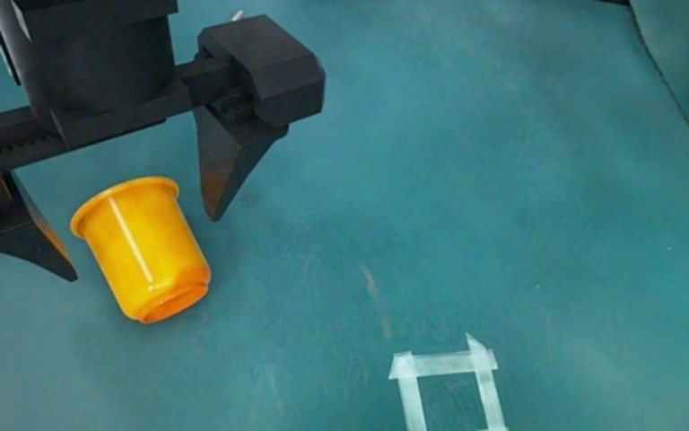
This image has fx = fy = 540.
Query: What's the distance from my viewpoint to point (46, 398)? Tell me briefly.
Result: Roughly 27.1 cm from the viewpoint.
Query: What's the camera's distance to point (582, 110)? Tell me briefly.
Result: It's 51.6 cm away.
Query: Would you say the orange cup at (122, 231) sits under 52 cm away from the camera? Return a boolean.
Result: true
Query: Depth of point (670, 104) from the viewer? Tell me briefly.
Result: Around 56.4 cm.
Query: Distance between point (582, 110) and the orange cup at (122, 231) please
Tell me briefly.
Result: My estimate is 43.3 cm.
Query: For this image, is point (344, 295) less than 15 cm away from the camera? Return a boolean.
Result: false
